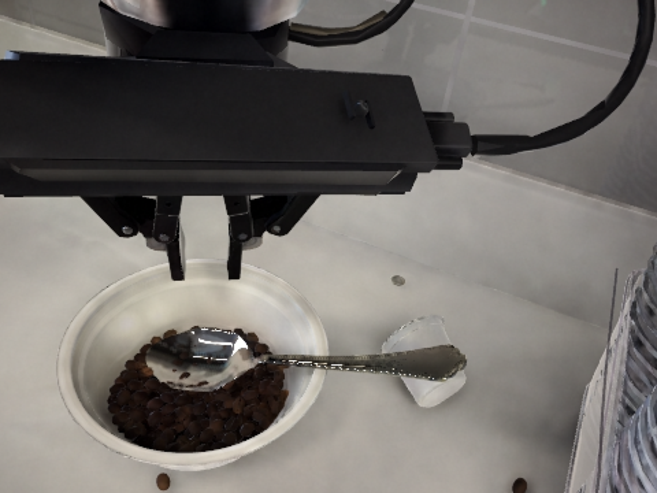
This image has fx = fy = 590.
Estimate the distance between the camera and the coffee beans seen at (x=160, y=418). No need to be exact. Approx. 34 cm
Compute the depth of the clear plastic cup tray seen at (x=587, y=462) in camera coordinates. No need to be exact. Approx. 32 cm
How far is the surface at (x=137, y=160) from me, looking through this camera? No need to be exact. Approx. 17 cm
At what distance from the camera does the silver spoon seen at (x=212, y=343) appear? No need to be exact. Approx. 40 cm
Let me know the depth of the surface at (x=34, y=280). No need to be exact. Approx. 46 cm
